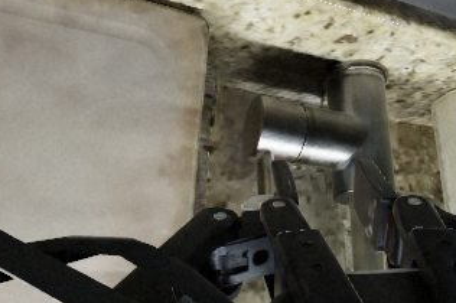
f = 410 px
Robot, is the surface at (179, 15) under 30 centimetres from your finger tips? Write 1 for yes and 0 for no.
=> 1
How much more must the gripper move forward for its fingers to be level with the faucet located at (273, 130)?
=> 11.2 centimetres.
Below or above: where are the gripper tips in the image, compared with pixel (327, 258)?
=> Above.
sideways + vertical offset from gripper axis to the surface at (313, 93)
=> 3.2 centimetres to the right; 1.4 centimetres down.
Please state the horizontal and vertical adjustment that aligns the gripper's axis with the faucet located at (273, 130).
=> 1.1 centimetres to the left; 1.6 centimetres down.
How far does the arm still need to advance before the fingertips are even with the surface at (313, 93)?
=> 21.2 centimetres.
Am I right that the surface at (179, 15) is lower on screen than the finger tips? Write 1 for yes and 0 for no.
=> 0.
